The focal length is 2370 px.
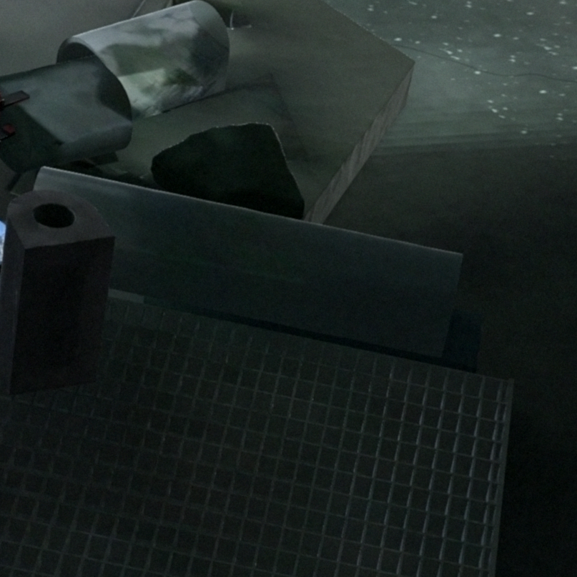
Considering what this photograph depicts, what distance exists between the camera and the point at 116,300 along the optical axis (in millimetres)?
4181

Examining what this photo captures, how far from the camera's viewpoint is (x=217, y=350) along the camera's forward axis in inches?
162.54

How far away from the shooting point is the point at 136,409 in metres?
3.940

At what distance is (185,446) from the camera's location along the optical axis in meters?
3.897

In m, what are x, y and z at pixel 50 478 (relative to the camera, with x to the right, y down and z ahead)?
(-0.377, 0.301, 3.756)

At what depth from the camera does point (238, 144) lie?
4.576 metres

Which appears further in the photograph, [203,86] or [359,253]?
[203,86]

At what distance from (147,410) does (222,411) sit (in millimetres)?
132

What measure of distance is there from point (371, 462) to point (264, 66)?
1.355m

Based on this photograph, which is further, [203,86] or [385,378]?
[203,86]

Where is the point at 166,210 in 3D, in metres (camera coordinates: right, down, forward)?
(-0.212, -0.136, 4.143)

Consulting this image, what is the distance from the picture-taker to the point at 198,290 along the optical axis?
4.165 metres

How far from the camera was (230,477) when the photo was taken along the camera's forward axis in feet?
12.627

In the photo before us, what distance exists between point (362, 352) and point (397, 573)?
572 mm

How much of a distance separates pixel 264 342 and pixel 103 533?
514 millimetres

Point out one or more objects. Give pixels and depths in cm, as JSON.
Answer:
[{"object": "long rounded block", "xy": [270, 252], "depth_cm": 412.6}, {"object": "dark grey hollow block", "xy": [29, 335], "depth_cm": 385.0}]

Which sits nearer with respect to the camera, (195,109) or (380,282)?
(380,282)

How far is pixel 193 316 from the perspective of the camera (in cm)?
417.7
